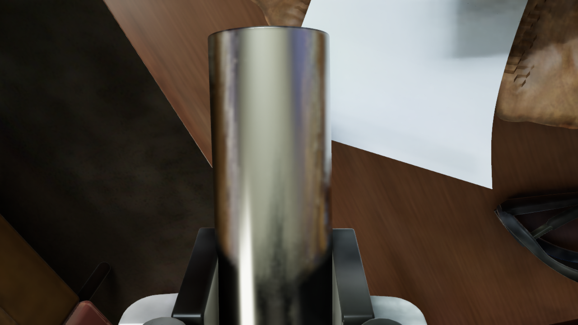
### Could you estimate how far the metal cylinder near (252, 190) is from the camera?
The camera is separated from the metal cylinder near (252, 190) by 113 millimetres.

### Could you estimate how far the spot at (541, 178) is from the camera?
The camera is separated from the spot at (541, 178) by 254 millimetres.

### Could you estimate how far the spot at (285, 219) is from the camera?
The camera is separated from the spot at (285, 219) by 113 millimetres.

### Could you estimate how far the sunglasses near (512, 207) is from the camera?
The camera is separated from the sunglasses near (512, 207) by 249 millimetres.

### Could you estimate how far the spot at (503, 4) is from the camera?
The camera is separated from the spot at (503, 4) by 184 millimetres.

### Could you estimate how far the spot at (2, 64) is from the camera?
The camera is separated from the spot at (2, 64) by 743 millimetres.

